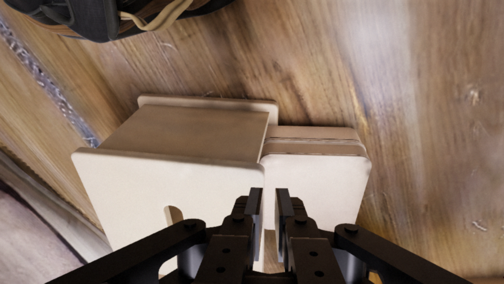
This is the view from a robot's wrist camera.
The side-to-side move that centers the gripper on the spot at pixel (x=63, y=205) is 31cm to the left.
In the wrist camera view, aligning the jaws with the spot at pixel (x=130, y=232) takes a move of 13cm to the left and 7cm down.
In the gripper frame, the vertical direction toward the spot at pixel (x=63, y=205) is down.
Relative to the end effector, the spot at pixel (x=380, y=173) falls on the right.
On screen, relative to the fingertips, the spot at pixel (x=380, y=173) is higher.
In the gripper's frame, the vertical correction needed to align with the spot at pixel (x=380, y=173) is 3cm down.
